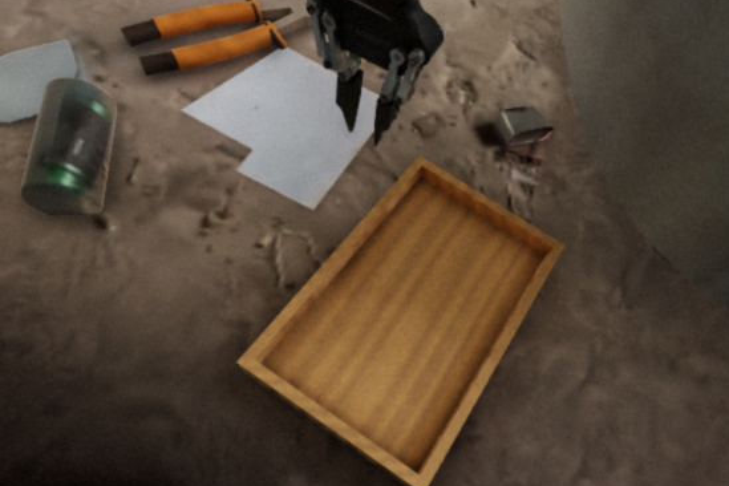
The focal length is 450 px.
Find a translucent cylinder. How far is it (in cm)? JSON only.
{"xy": [61, 161], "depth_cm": 32.3}
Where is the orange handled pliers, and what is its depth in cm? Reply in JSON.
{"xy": [251, 41], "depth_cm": 43.3}
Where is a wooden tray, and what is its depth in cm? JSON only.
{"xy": [308, 291], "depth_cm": 33.3}
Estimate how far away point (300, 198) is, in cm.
39.0
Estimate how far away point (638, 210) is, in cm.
34.8
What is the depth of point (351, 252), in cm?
36.2
